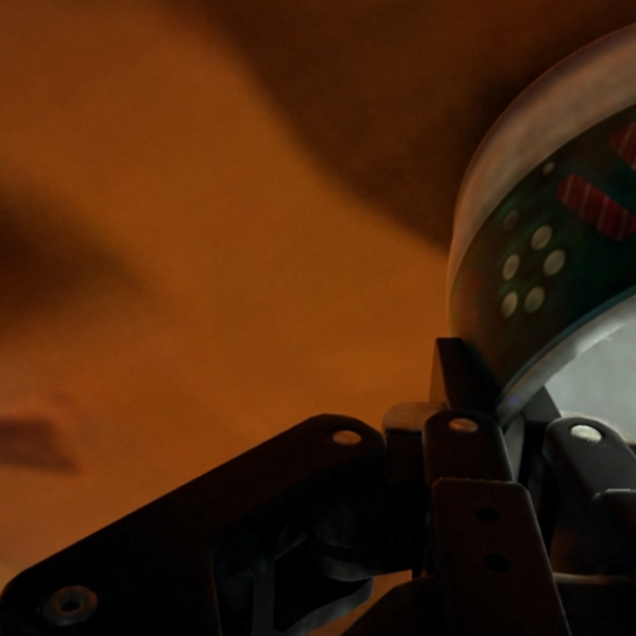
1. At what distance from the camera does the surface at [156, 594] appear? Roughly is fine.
approximately 9 cm
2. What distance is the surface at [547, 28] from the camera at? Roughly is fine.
approximately 19 cm
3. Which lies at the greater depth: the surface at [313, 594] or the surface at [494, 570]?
the surface at [313, 594]
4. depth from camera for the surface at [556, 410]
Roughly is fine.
approximately 14 cm
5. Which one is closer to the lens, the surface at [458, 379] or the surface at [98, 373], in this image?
the surface at [458, 379]
